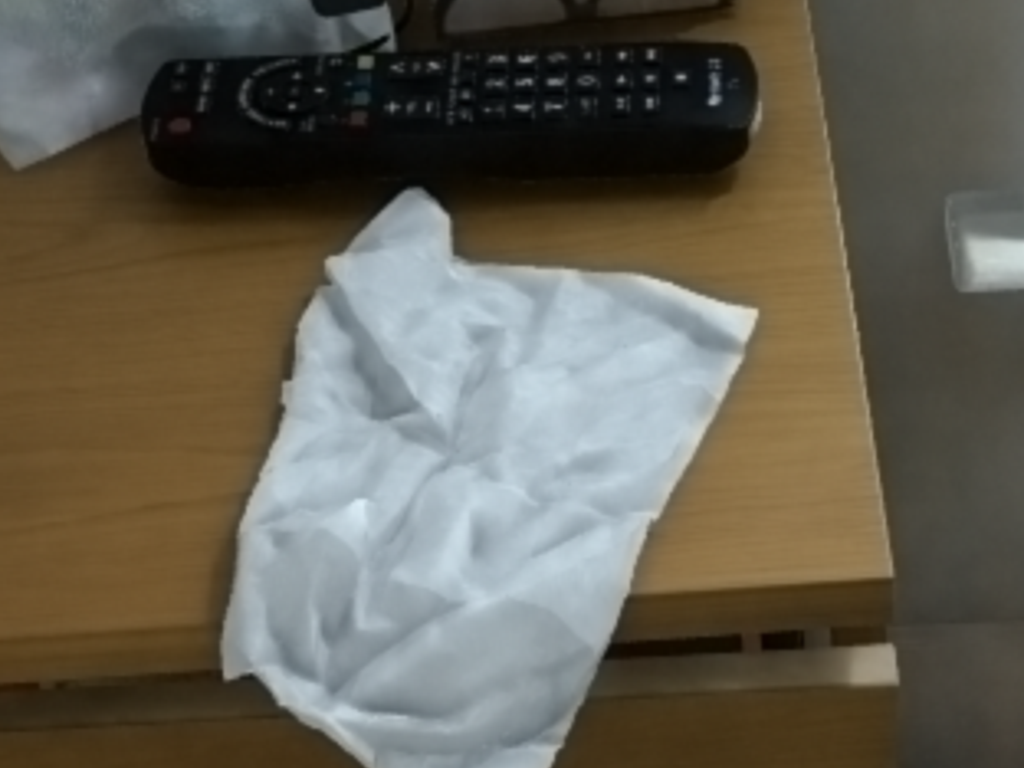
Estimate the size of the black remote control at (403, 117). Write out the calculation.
Actual span ≈ 21.4 cm
Edges: (141, 127), (761, 105)
Span in pixels = √((761 - 141)² + (127 - 105)²) = 620 px
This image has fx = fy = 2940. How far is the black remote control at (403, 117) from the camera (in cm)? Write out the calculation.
Distance = focal length × actual span / span in pixels = 2940 × 21.4 / 620 = 101.5 cm
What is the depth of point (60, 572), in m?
0.912
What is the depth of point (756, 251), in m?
0.985
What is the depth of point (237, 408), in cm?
95.6
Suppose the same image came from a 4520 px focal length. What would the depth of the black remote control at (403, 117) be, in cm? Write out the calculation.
Distance = focal length × actual span / span in pixels = 4520 × 21.4 / 620 = 156.0 cm
